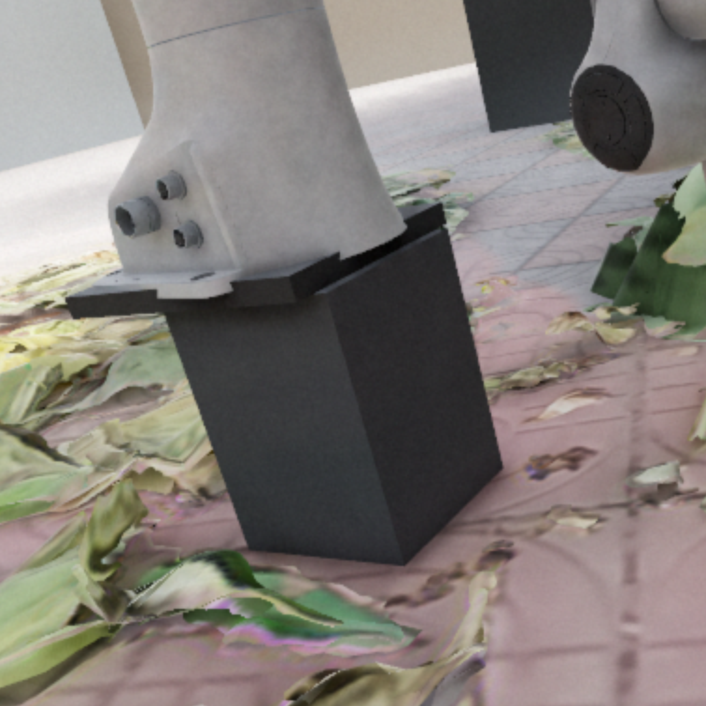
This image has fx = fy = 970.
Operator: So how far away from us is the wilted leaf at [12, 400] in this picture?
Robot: 46.2 inches
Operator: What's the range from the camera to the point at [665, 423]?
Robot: 28.6 inches
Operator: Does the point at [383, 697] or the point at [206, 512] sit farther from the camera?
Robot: the point at [206, 512]
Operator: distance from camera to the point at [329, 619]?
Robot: 22.2 inches
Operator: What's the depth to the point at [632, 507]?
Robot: 24.3 inches
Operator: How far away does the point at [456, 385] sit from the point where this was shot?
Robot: 26.7 inches
